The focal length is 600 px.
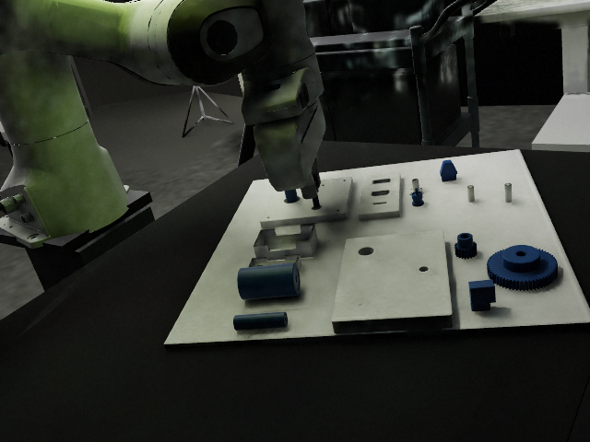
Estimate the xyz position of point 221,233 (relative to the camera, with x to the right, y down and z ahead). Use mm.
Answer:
(-96, 16, 782)

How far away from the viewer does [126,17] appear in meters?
0.644

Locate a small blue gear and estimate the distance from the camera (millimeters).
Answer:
(467,250), 598 millimeters

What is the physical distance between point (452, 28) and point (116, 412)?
1576 millimetres

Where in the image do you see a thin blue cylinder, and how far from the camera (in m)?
[257, 321], 0.559 m

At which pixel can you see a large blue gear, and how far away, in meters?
(511, 264), 0.549 meters

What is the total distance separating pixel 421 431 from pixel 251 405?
0.140m

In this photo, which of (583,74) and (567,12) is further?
(583,74)

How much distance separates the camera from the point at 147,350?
1.913 feet

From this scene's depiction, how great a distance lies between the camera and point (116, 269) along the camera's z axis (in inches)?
29.53

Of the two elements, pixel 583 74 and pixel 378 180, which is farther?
pixel 583 74

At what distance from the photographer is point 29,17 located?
0.554m

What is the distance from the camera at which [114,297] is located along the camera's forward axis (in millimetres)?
687

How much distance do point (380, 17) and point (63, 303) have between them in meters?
1.376

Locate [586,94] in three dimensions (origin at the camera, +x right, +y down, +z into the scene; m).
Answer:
(0.738, -0.320, 1.507)

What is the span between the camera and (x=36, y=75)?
2.496 ft

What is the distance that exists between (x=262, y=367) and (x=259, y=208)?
12.69 inches

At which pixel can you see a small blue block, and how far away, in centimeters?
[451, 175], 76.8 centimeters

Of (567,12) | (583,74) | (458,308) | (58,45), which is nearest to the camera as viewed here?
(458,308)

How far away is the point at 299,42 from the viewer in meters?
0.644

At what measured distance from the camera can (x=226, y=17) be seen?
573mm

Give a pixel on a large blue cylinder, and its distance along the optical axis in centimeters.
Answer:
(281, 278), 58.9 centimeters
